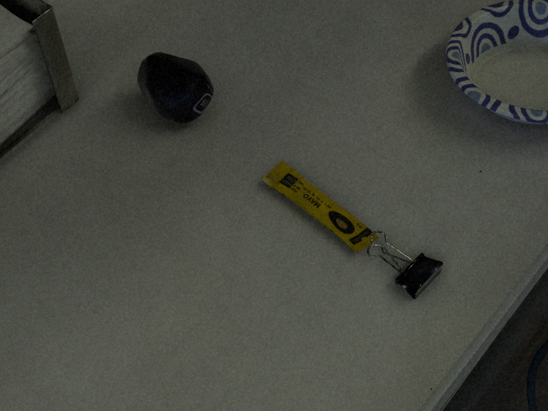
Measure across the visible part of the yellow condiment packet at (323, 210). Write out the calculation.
Actual size ≈ 10.6 cm
Endpoints: (271, 169), (368, 245)
Size in pixels = √((368 - 271)² + (245 - 169)²) = 123 px
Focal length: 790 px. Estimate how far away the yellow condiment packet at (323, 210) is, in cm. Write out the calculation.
Distance from the camera = focal length · actual size / size in pixels = 790 · 10.6 / 123 = 68.1 cm
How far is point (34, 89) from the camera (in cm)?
73.7
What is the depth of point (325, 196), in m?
0.66
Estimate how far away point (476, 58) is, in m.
0.72
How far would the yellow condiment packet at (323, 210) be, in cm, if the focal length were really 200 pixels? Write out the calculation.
Distance from the camera = focal length · actual size / size in pixels = 200 · 10.6 / 123 = 17.2 cm
